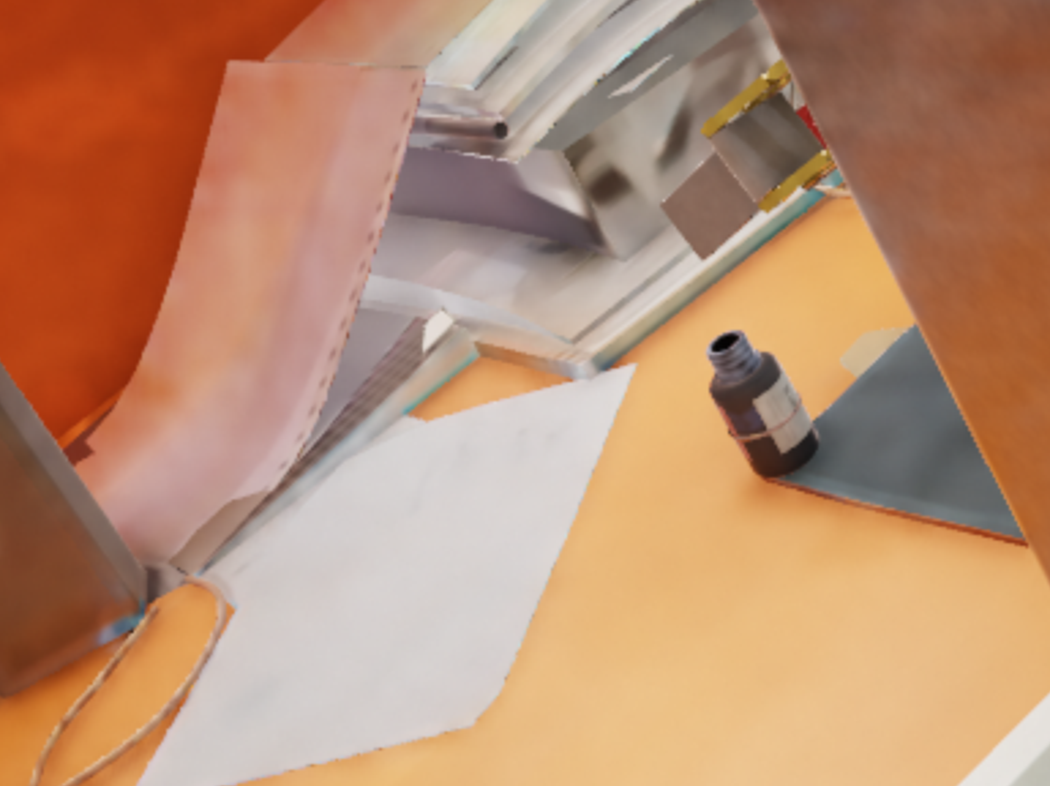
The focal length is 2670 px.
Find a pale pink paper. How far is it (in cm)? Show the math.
Pixel: (315, 252)
Endpoints: (147, 574), (339, 65)
Apparent size = sqrt((339 - 147)^2 + (574 - 65)^2) = 544 px
True size ≈ 23.6 cm
Depth = focal length * true size / apparent size = 2670 * 23.6 / 544 = 115.8 cm
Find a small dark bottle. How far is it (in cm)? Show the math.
Pixel: (781, 446)
Endpoints: (717, 335), (797, 469)
Apparent size = sqrt((797 - 717)^2 + (469 - 335)^2) = 156 px
True size ≈ 5.2 cm
Depth = focal length * true size / apparent size = 2670 * 5.2 / 156 = 89.0 cm
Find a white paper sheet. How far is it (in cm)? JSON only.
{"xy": [388, 558], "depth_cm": 98.3}
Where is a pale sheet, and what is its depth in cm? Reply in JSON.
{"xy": [238, 579], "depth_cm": 102.8}
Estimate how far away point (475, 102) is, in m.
1.08
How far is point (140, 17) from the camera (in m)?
1.27
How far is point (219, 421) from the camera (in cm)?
114.1
